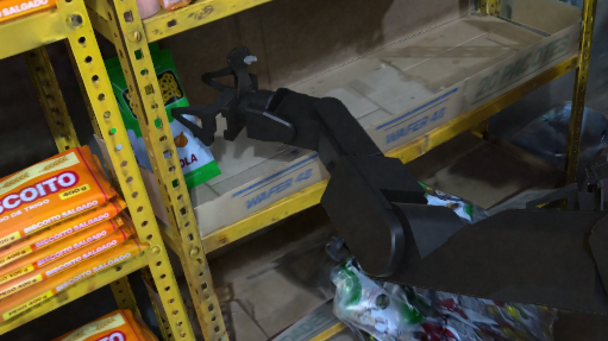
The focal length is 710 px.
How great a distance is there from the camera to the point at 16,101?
1.150m

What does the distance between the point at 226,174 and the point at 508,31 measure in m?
0.728

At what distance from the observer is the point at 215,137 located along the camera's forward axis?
129.7 cm

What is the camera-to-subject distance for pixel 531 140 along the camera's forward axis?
5.823 feet

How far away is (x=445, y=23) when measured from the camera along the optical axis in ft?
5.238

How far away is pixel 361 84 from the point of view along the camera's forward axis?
1.408m

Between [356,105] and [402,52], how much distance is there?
0.735 feet

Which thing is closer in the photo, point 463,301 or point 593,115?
point 463,301

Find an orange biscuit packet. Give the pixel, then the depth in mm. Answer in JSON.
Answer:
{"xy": [11, 308], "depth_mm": 894}

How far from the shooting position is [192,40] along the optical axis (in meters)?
1.256

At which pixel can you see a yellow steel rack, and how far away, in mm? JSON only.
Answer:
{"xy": [182, 245], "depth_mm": 1043}

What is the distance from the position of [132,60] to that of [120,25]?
4.7 centimetres

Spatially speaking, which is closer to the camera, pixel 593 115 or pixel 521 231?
pixel 521 231

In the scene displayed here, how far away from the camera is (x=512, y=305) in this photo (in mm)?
1404

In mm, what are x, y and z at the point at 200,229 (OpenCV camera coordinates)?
(-153, 88, 1055)

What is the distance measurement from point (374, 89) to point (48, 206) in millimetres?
706

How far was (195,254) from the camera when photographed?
1065 millimetres

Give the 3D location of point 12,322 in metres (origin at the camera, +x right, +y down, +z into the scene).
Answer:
(-0.381, 0.199, 0.924)
